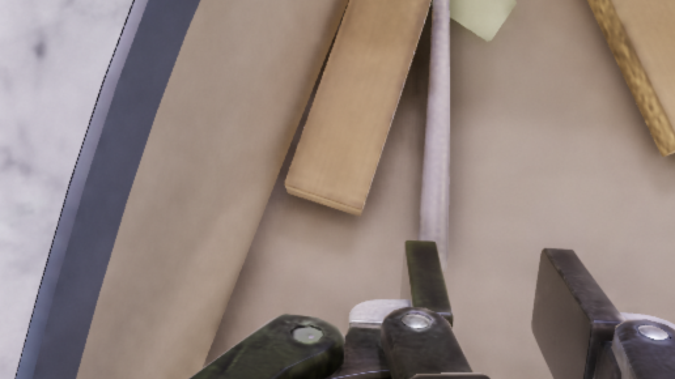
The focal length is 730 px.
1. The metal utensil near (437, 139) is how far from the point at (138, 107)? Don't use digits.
one hundred twenty-two millimetres
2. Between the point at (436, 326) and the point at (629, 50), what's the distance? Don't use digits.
one hundred fifty-six millimetres
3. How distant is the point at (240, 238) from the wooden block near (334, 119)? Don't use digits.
forty-seven millimetres
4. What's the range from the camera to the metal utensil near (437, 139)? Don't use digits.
two hundred thirty-nine millimetres
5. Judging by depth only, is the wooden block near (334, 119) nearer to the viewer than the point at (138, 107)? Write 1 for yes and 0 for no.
0
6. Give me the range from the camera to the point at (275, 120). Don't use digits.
two hundred twenty millimetres
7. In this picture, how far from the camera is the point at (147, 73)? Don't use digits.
one hundred forty millimetres
